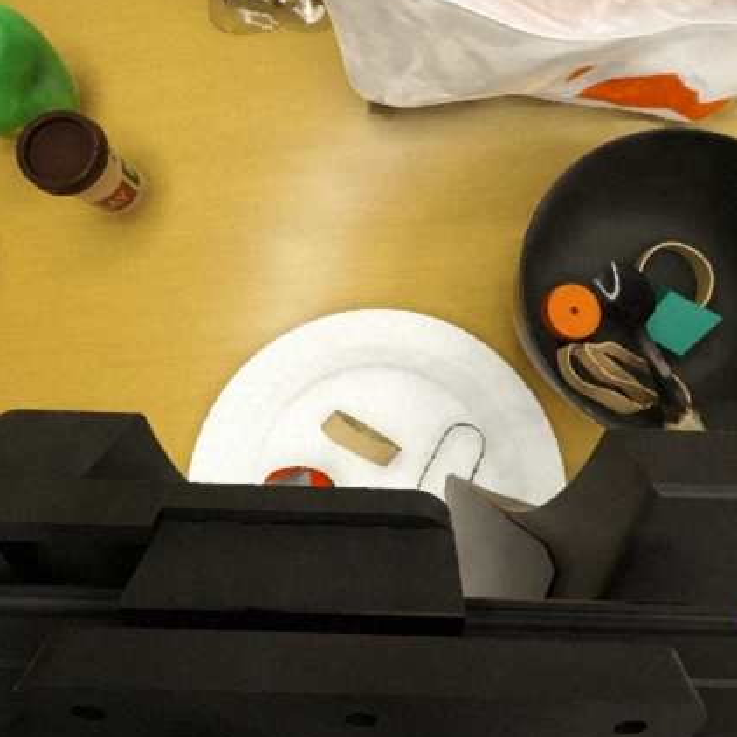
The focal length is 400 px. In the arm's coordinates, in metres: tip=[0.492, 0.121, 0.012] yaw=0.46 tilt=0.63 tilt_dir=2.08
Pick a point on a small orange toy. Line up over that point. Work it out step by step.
Small orange toy: at (578, 322)
Where the gripper would land: (384, 445)
Offset right in the picture ≈ 0.118 m
Offset up in the picture ≈ 0.076 m
Picture right, in the arm's axes = (cos(yaw), sin(yaw)) = (cos(0.46), sin(0.46)) = (0.896, 0.444)
Picture up, in the arm's axes = (-sin(yaw), cos(yaw)) = (-0.444, 0.896)
Move = offset right · picture right + offset up · picture up = 0.118 · (0.896, 0.444) + 0.076 · (-0.444, 0.896) = (0.072, 0.120) m
Goal = tip + move = (0.492, 0.121) + (0.072, 0.120) = (0.564, 0.241) m
Length of the move = √(0.072² + 0.120²) = 0.140 m
Already lined up (within 0.02 m)? 0.140 ≥ 0.02, so no
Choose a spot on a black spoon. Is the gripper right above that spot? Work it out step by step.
Black spoon: at (613, 287)
Where the gripper would land: (384, 445)
Offset right in the picture ≈ 0.146 m
Offset up in the picture ≈ 0.102 m
Picture right, in the arm's axes = (cos(yaw), sin(yaw)) = (cos(0.46), sin(0.46)) = (0.896, 0.444)
Picture up, in the arm's axes = (-sin(yaw), cos(yaw)) = (-0.444, 0.896)
Move = offset right · picture right + offset up · picture up = 0.146 · (0.896, 0.444) + 0.102 · (-0.444, 0.896) = (0.086, 0.156) m
Goal = tip + move = (0.492, 0.121) + (0.086, 0.156) = (0.578, 0.277) m
Length of the move = √(0.086² + 0.156²) = 0.178 m
Lined up (within 0.02 m)? 0.178 ≥ 0.02, so no
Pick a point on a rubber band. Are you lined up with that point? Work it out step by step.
Rubber band: at (613, 399)
Where the gripper would land: (384, 445)
Offset right in the picture ≈ 0.130 m
Offset up in the picture ≈ 0.030 m
Picture right, in the arm's axes = (cos(yaw), sin(yaw)) = (cos(0.46), sin(0.46)) = (0.896, 0.444)
Picture up, in the arm's axes = (-sin(yaw), cos(yaw)) = (-0.444, 0.896)
Move = offset right · picture right + offset up · picture up = 0.130 · (0.896, 0.444) + 0.030 · (-0.444, 0.896) = (0.103, 0.085) m
Goal = tip + move = (0.492, 0.121) + (0.103, 0.085) = (0.595, 0.206) m
Length of the move = √(0.103² + 0.085²) = 0.134 m
Lined up (within 0.02 m)? 0.134 ≥ 0.02, so no
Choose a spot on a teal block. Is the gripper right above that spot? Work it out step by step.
Teal block: at (675, 322)
Where the gripper would land: (384, 445)
Offset right in the picture ≈ 0.171 m
Offset up in the picture ≈ 0.076 m
Picture right, in the arm's axes = (cos(yaw), sin(yaw)) = (cos(0.46), sin(0.46)) = (0.896, 0.444)
Picture up, in the arm's axes = (-sin(yaw), cos(yaw)) = (-0.444, 0.896)
Move = offset right · picture right + offset up · picture up = 0.171 · (0.896, 0.444) + 0.076 · (-0.444, 0.896) = (0.119, 0.144) m
Goal = tip + move = (0.492, 0.121) + (0.119, 0.144) = (0.611, 0.265) m
Length of the move = √(0.119² + 0.144²) = 0.187 m
Lined up (within 0.02 m)? 0.187 ≥ 0.02, so no
